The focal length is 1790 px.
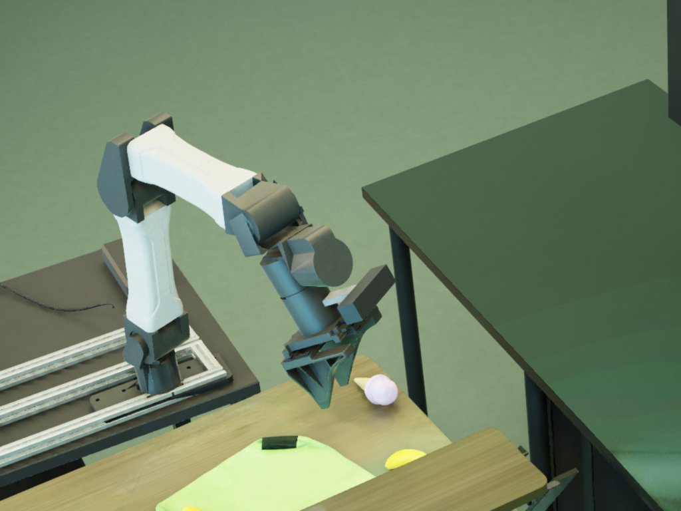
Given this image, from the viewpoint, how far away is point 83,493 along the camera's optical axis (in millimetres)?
2351

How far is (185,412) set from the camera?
8.347 ft

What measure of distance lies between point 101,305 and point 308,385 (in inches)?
23.56

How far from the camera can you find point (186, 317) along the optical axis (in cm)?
247.9

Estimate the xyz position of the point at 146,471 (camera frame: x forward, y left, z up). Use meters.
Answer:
(2.374, 0.257, -0.287)

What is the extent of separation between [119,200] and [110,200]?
0.069 ft

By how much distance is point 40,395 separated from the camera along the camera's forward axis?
2567 mm

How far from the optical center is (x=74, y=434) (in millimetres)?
2502

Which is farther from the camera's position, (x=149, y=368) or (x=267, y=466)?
(x=149, y=368)

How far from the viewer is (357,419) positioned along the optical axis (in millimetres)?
2415

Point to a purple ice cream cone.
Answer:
[374, 390]

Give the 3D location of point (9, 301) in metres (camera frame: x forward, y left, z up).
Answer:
(2.818, 0.521, -0.072)

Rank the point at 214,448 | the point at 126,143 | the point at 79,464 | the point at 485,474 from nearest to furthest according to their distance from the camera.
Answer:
the point at 485,474
the point at 126,143
the point at 214,448
the point at 79,464

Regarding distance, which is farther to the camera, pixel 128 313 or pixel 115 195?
pixel 128 313

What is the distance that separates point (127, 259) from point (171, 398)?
0.244 meters

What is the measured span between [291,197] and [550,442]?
2.722 feet

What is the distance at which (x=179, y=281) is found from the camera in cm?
280.9

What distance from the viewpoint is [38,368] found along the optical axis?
8.633 feet
